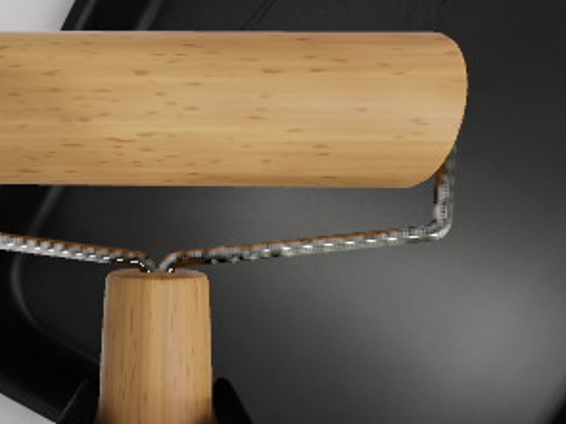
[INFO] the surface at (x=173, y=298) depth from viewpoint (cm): 7
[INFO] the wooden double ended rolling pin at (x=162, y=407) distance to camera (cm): 7
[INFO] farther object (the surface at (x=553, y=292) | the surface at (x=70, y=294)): surface at (x=553, y=292)
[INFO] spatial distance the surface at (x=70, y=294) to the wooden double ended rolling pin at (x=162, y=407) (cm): 9
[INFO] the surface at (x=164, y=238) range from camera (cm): 15
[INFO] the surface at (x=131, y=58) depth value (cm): 7
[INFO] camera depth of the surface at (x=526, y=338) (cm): 19
